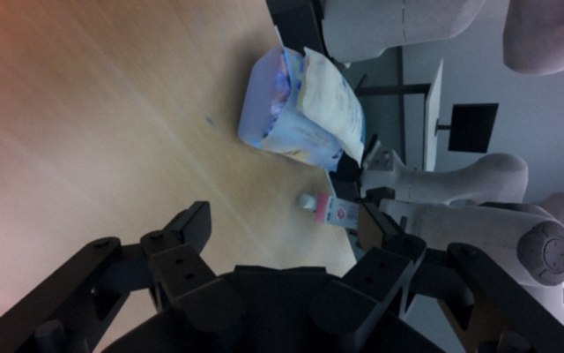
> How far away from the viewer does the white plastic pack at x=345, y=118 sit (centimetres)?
32.6 centimetres
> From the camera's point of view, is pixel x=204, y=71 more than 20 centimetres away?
yes
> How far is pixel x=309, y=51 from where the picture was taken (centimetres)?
30.1 centimetres
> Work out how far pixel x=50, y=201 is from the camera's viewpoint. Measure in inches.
7.9 inches
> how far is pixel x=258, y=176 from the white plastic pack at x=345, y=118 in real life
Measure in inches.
6.4 inches
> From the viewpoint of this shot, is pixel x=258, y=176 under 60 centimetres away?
yes
